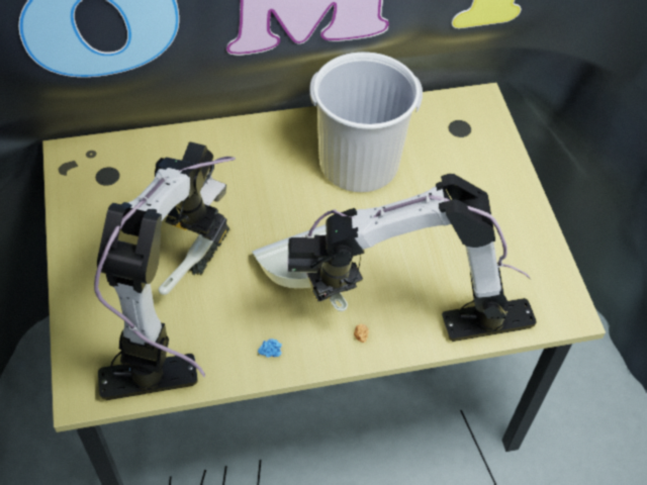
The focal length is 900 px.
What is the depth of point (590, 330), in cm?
197.7
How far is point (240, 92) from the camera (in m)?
2.183
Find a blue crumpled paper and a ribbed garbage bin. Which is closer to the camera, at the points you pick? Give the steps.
Blue crumpled paper: at (268, 350), depth ~ 189.9 cm
Ribbed garbage bin: at (388, 91), depth ~ 215.7 cm
Comparison: 189.9 < 215.7
Closer: blue crumpled paper
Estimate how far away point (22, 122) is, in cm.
212.7
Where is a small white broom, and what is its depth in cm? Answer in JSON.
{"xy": [200, 255], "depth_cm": 199.8}
